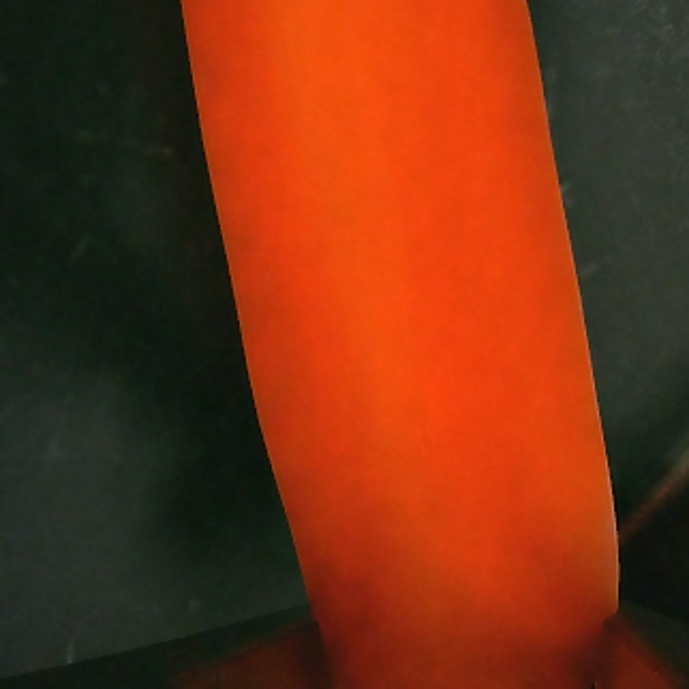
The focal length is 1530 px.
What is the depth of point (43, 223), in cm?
17.4
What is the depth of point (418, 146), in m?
0.141
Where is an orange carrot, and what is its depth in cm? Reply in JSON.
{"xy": [450, 240], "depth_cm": 14.5}
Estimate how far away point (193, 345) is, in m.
0.190
